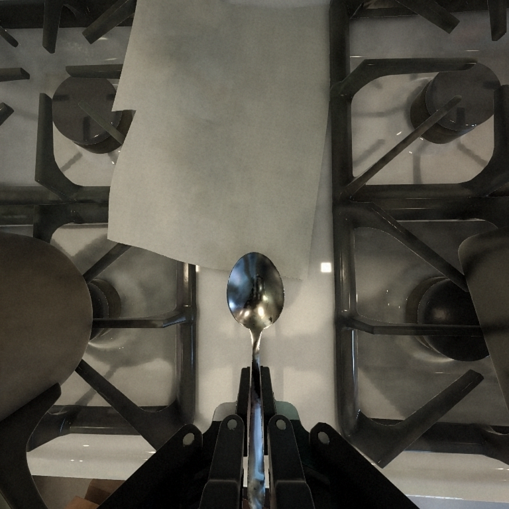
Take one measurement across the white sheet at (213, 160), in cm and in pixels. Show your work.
True span ~ 28.0 cm
Edges: (200, 266), (233, 4)
Span in pixels = sqrt((233 - 200)**2 + (266 - 4)**2) = 264 px
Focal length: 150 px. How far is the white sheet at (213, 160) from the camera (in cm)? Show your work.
Depth = focal length * true span / span in pixels = 150 * 28.0 / 264 = 15.9 cm
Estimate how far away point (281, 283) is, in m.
0.10
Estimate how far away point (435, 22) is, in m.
0.13
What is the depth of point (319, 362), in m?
0.15
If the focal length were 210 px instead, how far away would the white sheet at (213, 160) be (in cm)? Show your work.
Depth = focal length * true span / span in pixels = 210 * 28.0 / 264 = 22.3 cm
